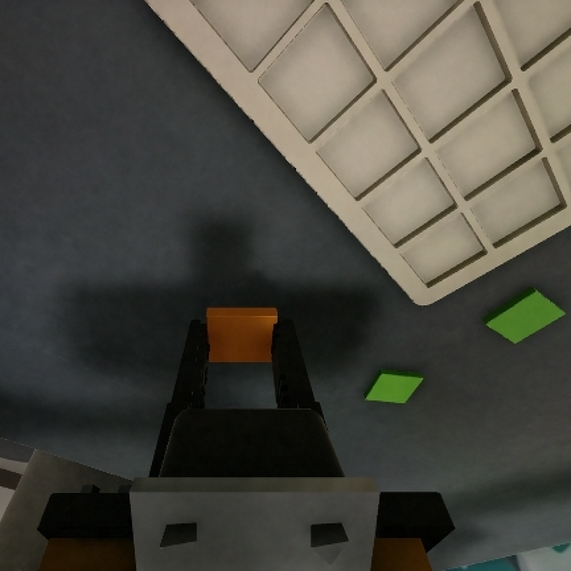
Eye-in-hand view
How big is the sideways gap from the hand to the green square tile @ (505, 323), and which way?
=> The left/right gap between the gripper fingers and the green square tile @ (505, 323) measures 13.4 cm to the right.
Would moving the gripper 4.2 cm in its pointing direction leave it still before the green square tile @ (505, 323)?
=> no
